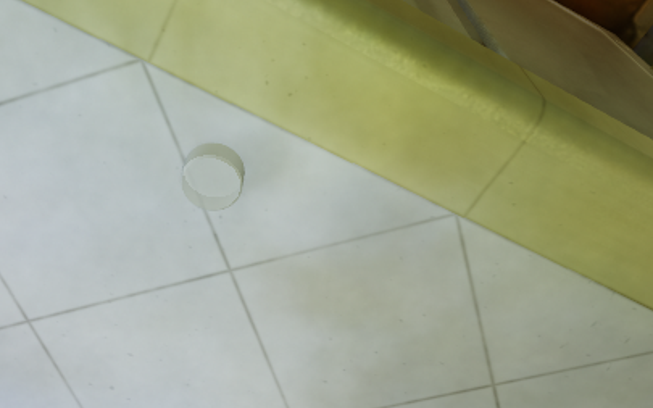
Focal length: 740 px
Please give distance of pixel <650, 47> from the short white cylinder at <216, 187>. Approximately 103.9 cm
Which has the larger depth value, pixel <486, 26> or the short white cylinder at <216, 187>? Pixel <486, 26>
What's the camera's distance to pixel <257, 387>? Approximately 38.8 cm
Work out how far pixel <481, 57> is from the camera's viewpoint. Approximately 32.6 cm
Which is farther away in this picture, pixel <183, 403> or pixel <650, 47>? Pixel <650, 47>
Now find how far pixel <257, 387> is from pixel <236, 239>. Approximately 9.4 cm
